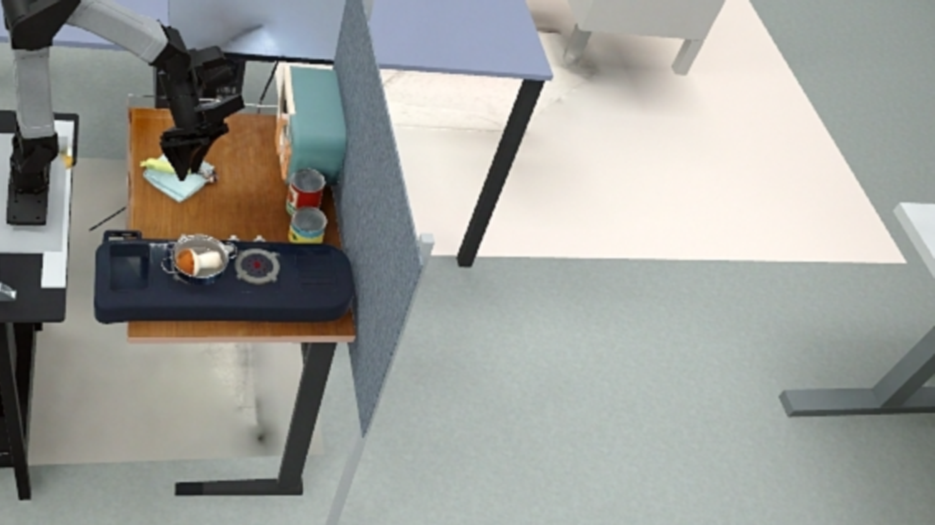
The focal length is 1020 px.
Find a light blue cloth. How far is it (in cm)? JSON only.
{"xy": [160, 178], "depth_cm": 198.7}
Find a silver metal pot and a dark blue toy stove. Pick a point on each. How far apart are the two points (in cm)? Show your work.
Silver metal pot: at (206, 274), depth ≈ 181.3 cm
Dark blue toy stove: at (265, 272), depth ≈ 185.1 cm
Difference in the image plane ≈ 10.1 cm
Depth difference = 185.1 - 181.3 = 3.8 cm
Distance = sqrt(difference in the image plane^2 + depth difference^2) = sqrt(10.1^2 + 3.8^2) = 10.8 cm
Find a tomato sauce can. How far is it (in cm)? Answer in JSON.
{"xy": [300, 198], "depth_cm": 196.4}
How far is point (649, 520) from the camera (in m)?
2.55
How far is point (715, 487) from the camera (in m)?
2.66
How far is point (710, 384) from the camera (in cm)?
288.3
